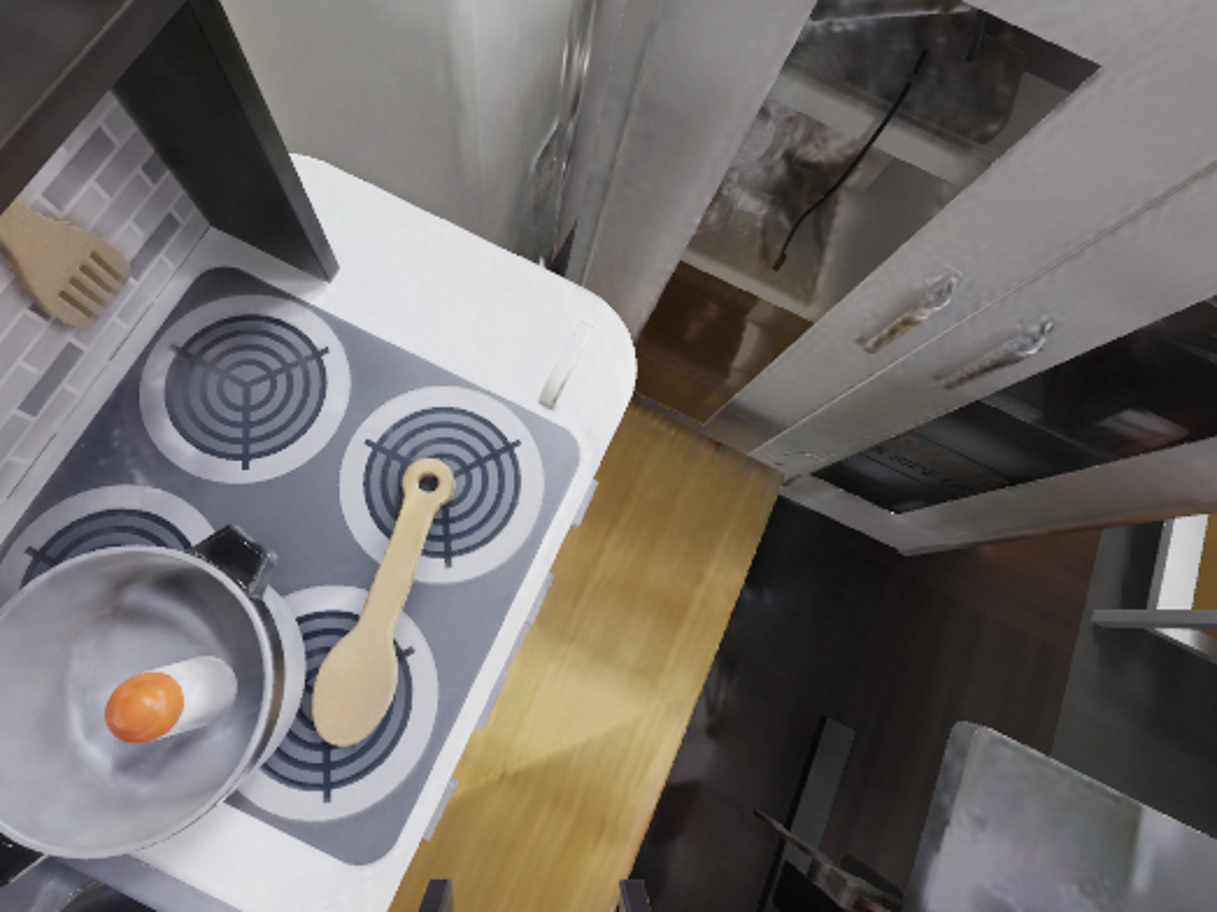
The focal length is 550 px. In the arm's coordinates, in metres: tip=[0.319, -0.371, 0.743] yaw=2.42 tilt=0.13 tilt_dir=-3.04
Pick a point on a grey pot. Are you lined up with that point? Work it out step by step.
Grey pot: at (29, 747)
Where the gripper would land: (506, 669)
Gap right in the image: about -0.223 m
Gap up in the image: about 0.023 m, ignoring height (the point only appears below the landing spot because of the viewpoint)
Image right, in the arm's axes = (cos(yaw), sin(yaw)) = (cos(2.42), sin(2.42)) = (-0.751, 0.661)
Image up, in the arm's axes = (-sin(yaw), cos(yaw)) = (-0.661, -0.751)
Move = gap right * image right + gap up * image up = -0.223 * (-0.751, 0.661) + 0.023 * (-0.661, -0.751) = (0.152, -0.165) m
New position = tip + move = (0.319, -0.371) + (0.152, -0.165) = (0.471, -0.536) m
Length of the move = sqrt(0.152^2 + (-0.165)^2) = 0.224 m
Lined up (within 0.02 m)? 0.224 >= 0.02, so no
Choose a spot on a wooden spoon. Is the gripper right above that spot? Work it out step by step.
Wooden spoon: at (343, 720)
Where the gripper would land: (506, 669)
Gap right in the image: about -0.092 m
Gap up in the image: about 0.029 m, ignoring height (the point only appears below the landing spot because of the viewpoint)
Image right, in the arm's axes = (cos(yaw), sin(yaw)) = (cos(2.42), sin(2.42)) = (-0.751, 0.661)
Image up, in the arm's axes = (-sin(yaw), cos(yaw)) = (-0.661, -0.751)
Move = gap right * image right + gap up * image up = -0.092 * (-0.751, 0.661) + 0.029 * (-0.661, -0.751) = (0.050, -0.083) m
New position = tip + move = (0.319, -0.371) + (0.050, -0.083) = (0.369, -0.454) m
Length of the move = sqrt(0.050^2 + (-0.083)^2) = 0.097 m
Lined up (within 0.02 m)? 0.097 >= 0.02, so no
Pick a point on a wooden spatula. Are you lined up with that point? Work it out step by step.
Wooden spatula: at (47, 257)
Where the gripper would land: (506, 669)
Gap right in the image: about -0.223 m
Gap up in the image: about 0.243 m
Image right, in the arm's axes = (cos(yaw), sin(yaw)) = (cos(2.42), sin(2.42)) = (-0.751, 0.661)
Image up, in the arm's axes = (-sin(yaw), cos(yaw)) = (-0.661, -0.751)
Move = gap right * image right + gap up * image up = -0.223 * (-0.751, 0.661) + 0.243 * (-0.661, -0.751) = (0.007, -0.330) m
New position = tip + move = (0.319, -0.371) + (0.007, -0.330) = (0.326, -0.701) m
Length of the move = sqrt(0.007^2 + (-0.330)^2) = 0.330 m
Lined up (within 0.02 m)? 0.330 >= 0.02, so no
